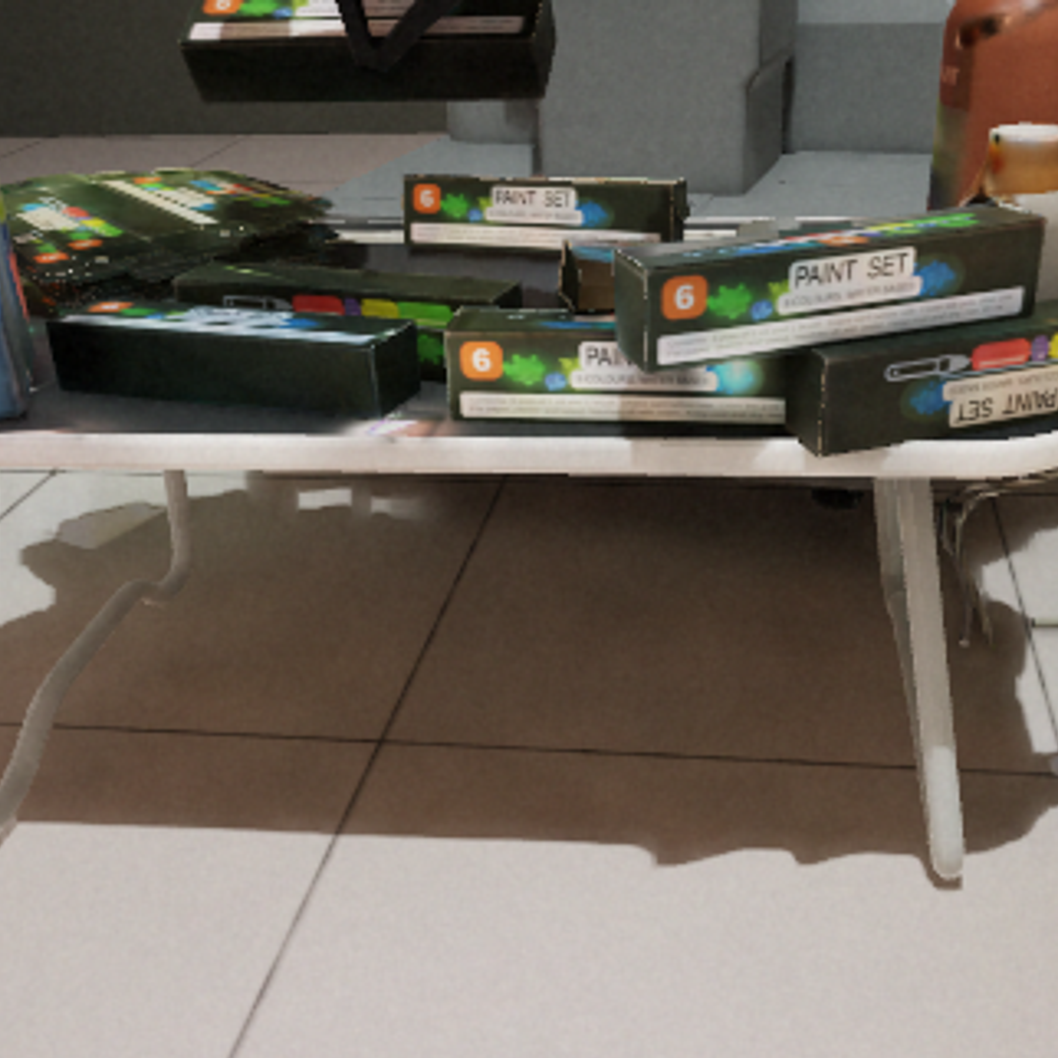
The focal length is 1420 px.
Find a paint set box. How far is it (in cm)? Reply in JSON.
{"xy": [244, 346], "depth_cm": 63.6}
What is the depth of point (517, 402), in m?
0.622
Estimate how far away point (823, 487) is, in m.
1.085
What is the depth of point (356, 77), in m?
0.676
